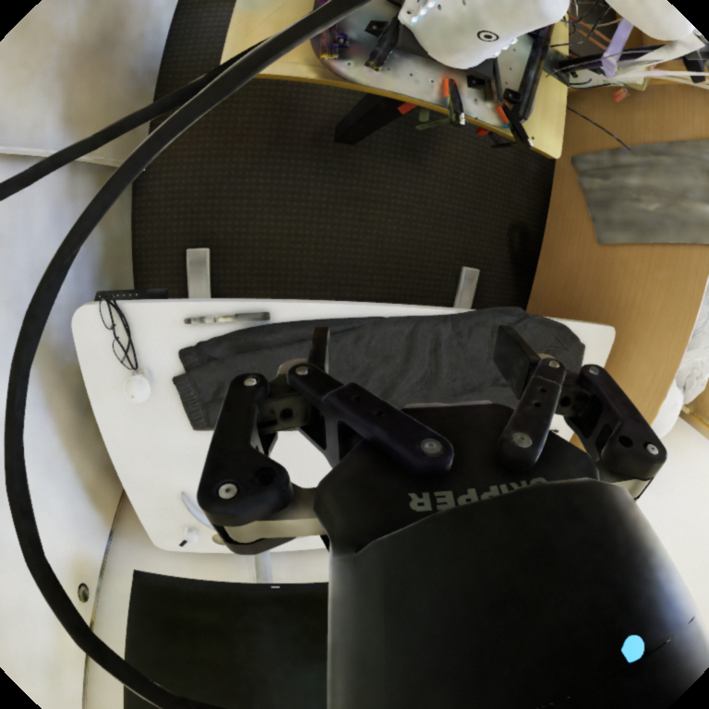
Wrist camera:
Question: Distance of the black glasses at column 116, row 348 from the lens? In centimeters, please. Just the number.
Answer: 45.1

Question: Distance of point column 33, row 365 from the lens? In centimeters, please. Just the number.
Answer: 46.9

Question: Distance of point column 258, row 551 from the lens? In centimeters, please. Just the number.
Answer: 7.8

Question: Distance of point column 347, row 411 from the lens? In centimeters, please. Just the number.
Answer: 9.0

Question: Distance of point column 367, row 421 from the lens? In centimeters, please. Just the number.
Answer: 8.6

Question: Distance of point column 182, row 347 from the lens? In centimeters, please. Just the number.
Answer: 49.5

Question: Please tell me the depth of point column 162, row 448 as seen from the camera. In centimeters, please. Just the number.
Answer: 56.9

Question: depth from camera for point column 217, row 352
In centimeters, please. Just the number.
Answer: 50.8

